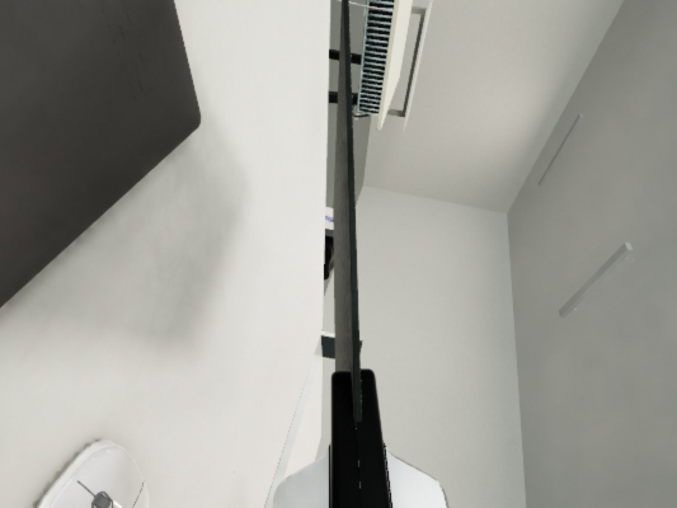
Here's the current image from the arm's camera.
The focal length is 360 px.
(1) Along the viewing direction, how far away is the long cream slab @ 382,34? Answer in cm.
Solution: approximately 119.0 centimetres
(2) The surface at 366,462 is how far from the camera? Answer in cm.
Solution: approximately 8.1 centimetres
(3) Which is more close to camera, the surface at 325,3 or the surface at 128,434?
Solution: the surface at 128,434
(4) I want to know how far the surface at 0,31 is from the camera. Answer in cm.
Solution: approximately 10.1 centimetres
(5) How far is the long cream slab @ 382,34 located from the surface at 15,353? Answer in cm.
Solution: approximately 132.6 centimetres
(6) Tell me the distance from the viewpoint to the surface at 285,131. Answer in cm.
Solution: approximately 39.5 centimetres
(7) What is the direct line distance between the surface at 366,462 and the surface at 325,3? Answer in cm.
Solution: approximately 49.8 centimetres
